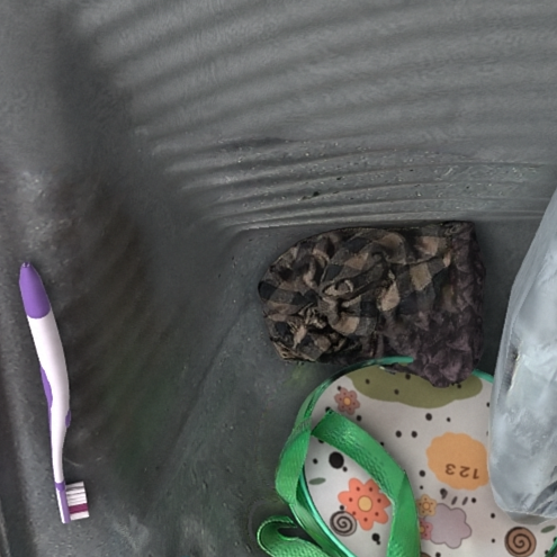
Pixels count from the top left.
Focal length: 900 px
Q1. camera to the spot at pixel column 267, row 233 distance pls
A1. Its depth is about 25.1 in.

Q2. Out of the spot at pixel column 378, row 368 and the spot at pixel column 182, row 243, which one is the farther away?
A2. The spot at pixel column 378, row 368 is the more distant one.

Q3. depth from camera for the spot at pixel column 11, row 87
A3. The depth is 14.2 in.

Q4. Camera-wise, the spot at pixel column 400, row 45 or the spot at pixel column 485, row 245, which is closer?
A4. The spot at pixel column 400, row 45 is in front.

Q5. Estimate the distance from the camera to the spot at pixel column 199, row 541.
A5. Approximately 24.5 in.

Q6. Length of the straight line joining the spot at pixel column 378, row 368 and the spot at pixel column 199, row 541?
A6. Estimated: 7.0 in.

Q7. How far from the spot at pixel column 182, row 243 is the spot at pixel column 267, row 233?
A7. Looks like 4.5 in.

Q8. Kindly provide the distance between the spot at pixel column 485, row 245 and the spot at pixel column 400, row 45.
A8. Around 12.0 in, point to point.

